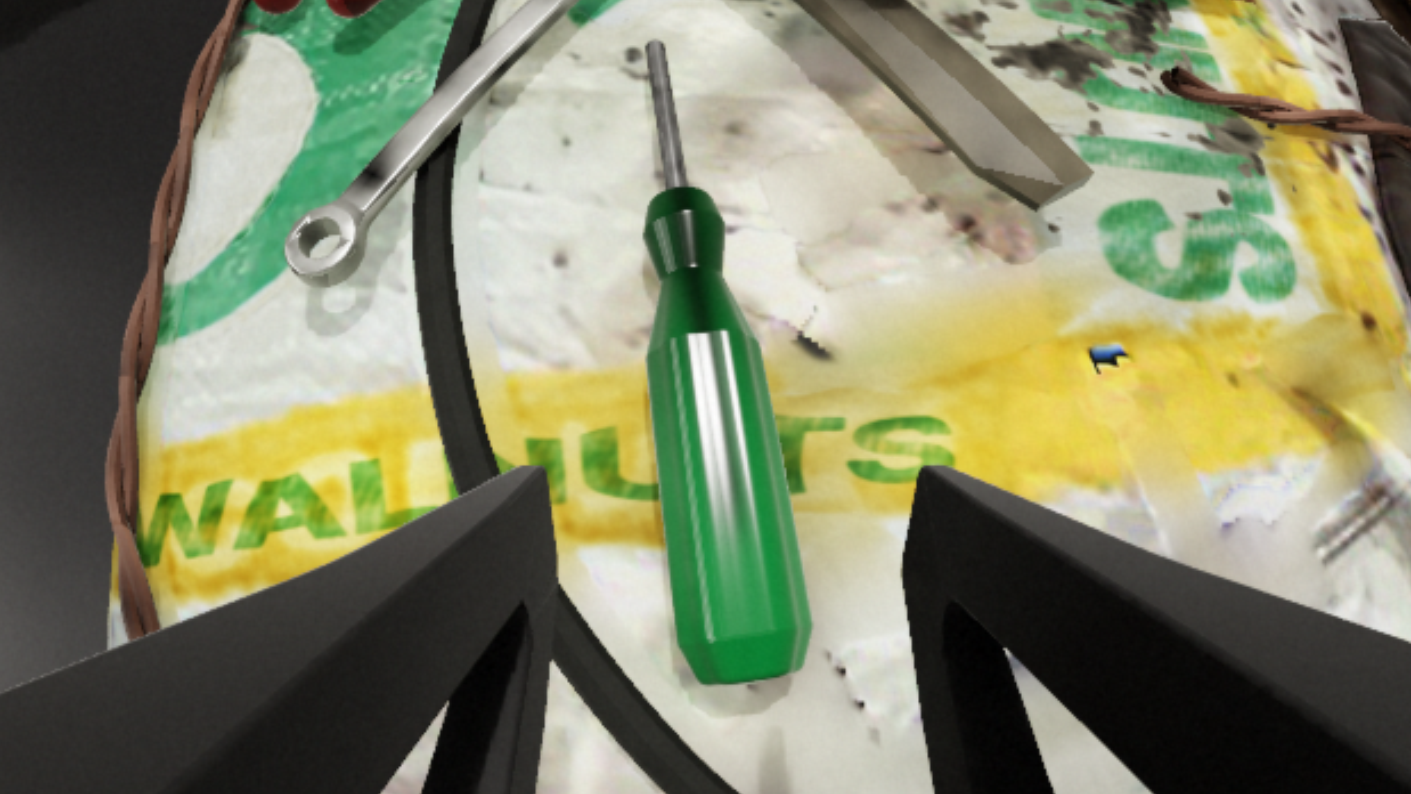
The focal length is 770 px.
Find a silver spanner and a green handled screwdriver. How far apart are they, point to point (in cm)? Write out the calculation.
Silver spanner: pixel (431, 131), depth ≈ 16.3 cm
Green handled screwdriver: pixel (723, 605), depth ≈ 12.9 cm
Offset in the image plane ≈ 11.9 cm
Depth offset = 16.3 - 12.9 = 3.4 cm
Distance = √(offset in the image plane² + depth offset²) = √(11.9² + 3.4²) = 12.4 cm
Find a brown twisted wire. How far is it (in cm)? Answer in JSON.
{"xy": [199, 96], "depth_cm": 18.1}
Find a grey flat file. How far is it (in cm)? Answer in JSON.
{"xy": [892, 55], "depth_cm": 16.5}
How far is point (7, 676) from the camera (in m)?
0.245
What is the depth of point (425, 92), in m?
0.183
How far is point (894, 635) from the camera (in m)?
0.150
